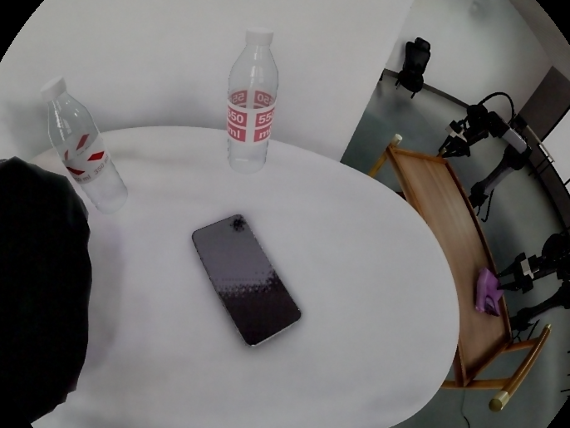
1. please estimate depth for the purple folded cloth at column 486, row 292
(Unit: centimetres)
Depth: 38.5 cm.
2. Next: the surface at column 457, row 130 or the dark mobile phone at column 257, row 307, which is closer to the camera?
It's the dark mobile phone at column 257, row 307.
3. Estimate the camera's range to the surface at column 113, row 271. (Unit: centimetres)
It's 23.5 cm away.
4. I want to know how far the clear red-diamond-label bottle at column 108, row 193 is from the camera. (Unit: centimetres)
24.2 cm or so.
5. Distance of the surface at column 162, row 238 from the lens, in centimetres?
Maybe 27.3 cm.
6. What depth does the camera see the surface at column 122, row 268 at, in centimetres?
It's about 24.0 cm away.
